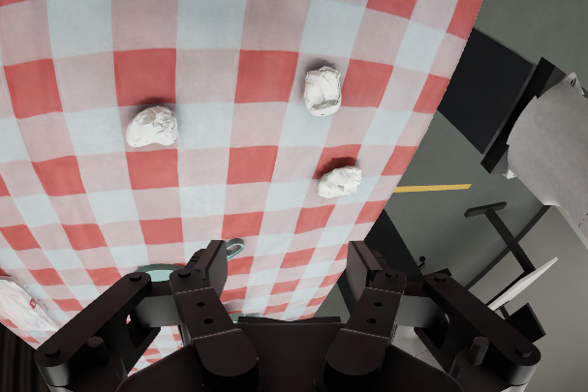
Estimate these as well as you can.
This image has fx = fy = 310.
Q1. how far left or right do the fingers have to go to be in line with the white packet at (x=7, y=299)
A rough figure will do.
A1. Left: 37 centimetres.

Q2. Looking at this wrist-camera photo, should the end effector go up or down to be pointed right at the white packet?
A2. Down.

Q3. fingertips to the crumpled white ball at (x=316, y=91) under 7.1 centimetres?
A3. Nope.

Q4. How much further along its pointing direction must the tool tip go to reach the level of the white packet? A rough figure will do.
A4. 9 centimetres.

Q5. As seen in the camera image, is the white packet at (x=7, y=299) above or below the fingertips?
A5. Below.

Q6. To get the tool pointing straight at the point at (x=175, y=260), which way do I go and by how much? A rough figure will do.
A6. Left: 12 centimetres and down: 8 centimetres.

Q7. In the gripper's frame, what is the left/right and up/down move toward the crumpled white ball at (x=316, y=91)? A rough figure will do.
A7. Right: 2 centimetres and up: 9 centimetres.

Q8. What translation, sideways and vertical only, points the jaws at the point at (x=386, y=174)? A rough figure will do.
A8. Right: 11 centimetres and up: 2 centimetres.

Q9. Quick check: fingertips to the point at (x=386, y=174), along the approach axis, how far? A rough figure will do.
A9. 17 centimetres.

